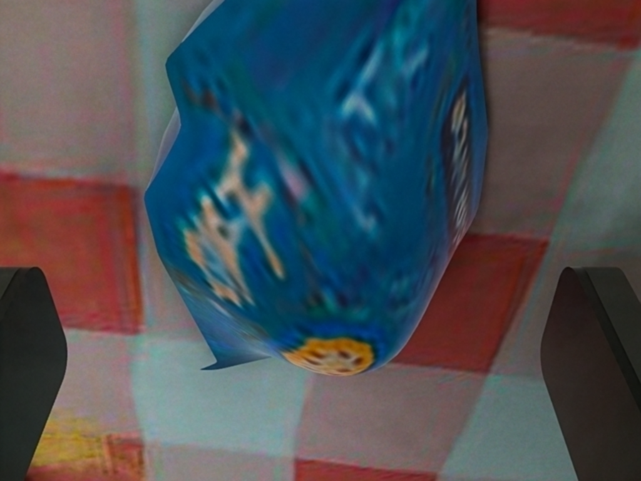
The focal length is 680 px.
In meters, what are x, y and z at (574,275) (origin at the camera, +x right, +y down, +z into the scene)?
(0.035, 0.005, 0.093)

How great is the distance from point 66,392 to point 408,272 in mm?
104

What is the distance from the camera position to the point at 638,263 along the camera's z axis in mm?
142

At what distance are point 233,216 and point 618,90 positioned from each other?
0.231 ft

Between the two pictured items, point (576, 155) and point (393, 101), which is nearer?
point (393, 101)

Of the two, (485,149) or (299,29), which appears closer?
(299,29)

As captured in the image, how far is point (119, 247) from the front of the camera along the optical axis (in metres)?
0.140

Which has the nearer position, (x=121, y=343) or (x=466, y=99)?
(x=466, y=99)

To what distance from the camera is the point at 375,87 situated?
0.096m

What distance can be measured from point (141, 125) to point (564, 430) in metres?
0.087

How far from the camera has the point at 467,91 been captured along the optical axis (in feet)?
0.363

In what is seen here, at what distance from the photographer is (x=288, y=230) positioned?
0.339ft

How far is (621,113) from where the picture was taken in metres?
0.121

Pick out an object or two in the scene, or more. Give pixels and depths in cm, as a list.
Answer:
- blue snack packet [335,243]: 10.3 cm

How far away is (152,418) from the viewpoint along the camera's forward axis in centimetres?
17.5

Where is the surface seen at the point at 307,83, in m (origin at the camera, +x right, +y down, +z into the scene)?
(-0.002, -0.022, 0.096)

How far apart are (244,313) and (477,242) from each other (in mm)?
52

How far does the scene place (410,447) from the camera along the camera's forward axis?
0.182 metres
